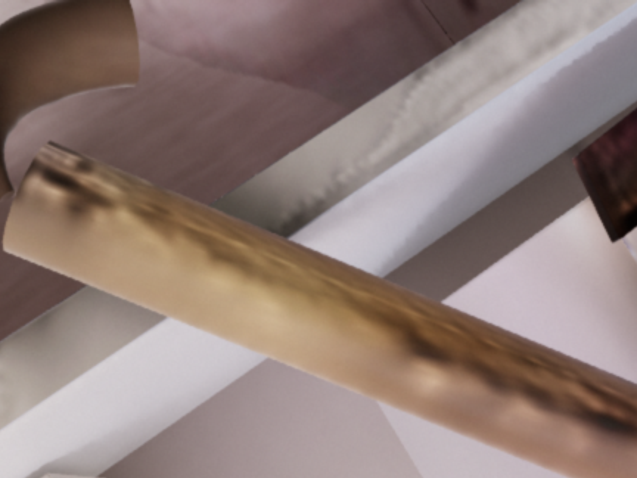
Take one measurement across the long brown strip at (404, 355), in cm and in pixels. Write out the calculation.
Actual span ≈ 2.7 cm
Opposite edges: (385, 404), (427, 298)
Span in pixels = √((427 - 385)² + (404 - 298)²) = 114 px
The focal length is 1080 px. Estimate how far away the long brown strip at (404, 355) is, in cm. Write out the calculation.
Distance = focal length · actual span / span in pixels = 1080 · 2.7 / 114 = 25.6 cm
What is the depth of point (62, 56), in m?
0.250
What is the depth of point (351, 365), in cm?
24.4
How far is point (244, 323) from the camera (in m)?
0.243
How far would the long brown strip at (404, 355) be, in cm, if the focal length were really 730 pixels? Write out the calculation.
Distance = focal length · actual span / span in pixels = 730 · 2.7 / 114 = 17.3 cm
